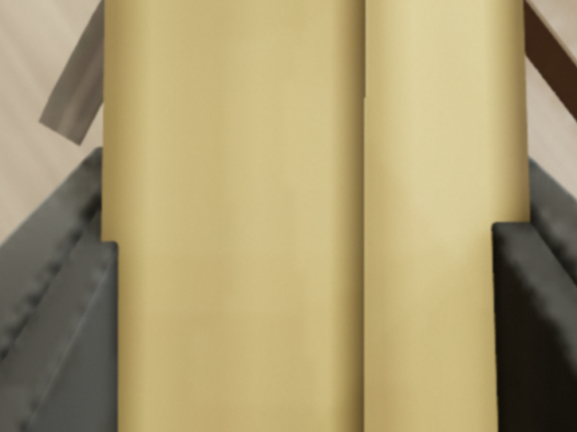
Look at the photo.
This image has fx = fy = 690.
- Give me the range from the camera to the spot at pixel x=447, y=90. (Unit: cm) Digits only.
= 5.4
- Could you check if the spot at pixel x=248, y=179 is closer to the camera than 3 cm?
= nope
- How far does the spot at pixel x=565, y=365 lie from the point of view of this shot? (Unit: cm) Digits only.
= 4.0
